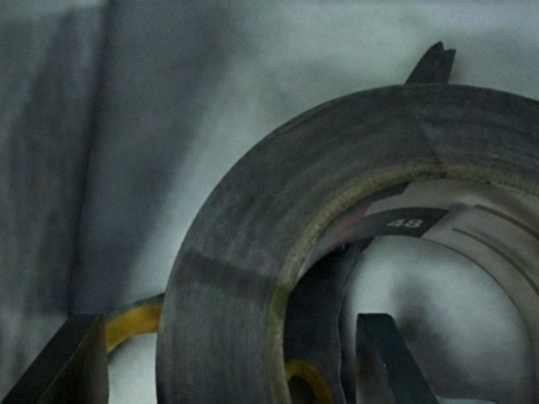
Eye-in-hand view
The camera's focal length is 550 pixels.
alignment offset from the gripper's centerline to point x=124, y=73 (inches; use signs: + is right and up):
-2.0, 2.2
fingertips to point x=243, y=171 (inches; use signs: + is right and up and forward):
0.1, 1.4, 0.7
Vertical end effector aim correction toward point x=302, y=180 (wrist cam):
up
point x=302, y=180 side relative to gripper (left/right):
right
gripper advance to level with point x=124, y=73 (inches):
5.2
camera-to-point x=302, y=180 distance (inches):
5.0
